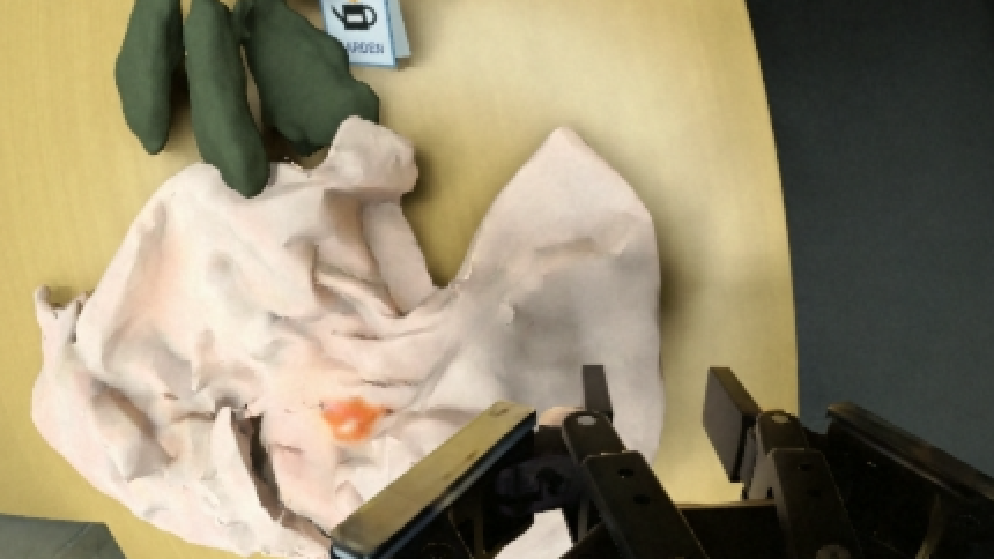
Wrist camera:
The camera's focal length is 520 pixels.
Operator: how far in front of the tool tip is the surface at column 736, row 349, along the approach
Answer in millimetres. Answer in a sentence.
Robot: That'd be 46 mm.
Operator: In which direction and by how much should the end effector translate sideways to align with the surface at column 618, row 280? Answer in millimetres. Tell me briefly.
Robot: From here, 12 mm left.
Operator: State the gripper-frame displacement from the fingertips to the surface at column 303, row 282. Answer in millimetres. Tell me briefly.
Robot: 123 mm left, 35 mm up and 11 mm forward.
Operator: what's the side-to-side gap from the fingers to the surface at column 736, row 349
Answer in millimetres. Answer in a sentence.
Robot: My estimate is 43 mm right.
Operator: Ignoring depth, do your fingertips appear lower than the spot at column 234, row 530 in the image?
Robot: No.
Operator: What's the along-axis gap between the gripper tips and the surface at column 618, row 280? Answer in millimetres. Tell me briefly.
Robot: 16 mm or so.
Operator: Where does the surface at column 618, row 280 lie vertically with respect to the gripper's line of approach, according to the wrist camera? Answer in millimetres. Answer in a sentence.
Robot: Shift 34 mm up to line up.
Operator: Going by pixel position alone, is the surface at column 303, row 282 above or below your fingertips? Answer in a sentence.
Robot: In the photo, the surface at column 303, row 282 is above the fingertips.
